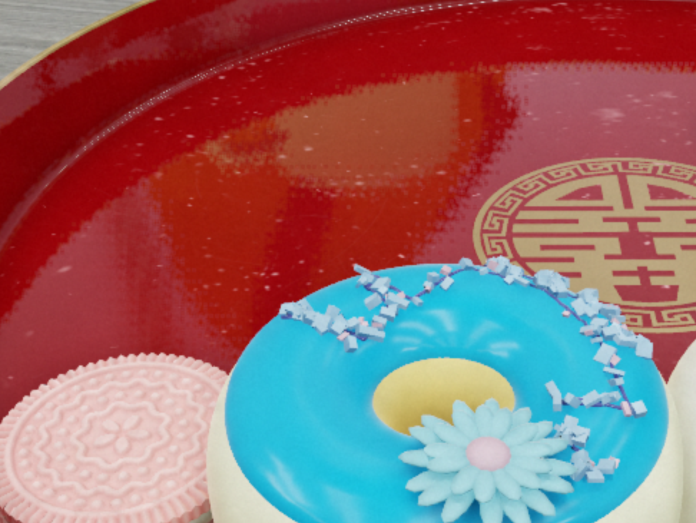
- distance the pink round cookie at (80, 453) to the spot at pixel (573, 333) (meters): 0.080
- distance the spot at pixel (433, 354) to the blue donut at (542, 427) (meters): 0.030
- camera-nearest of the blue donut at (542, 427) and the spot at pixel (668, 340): blue donut at (542, 427)
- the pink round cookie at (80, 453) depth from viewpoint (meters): 0.178
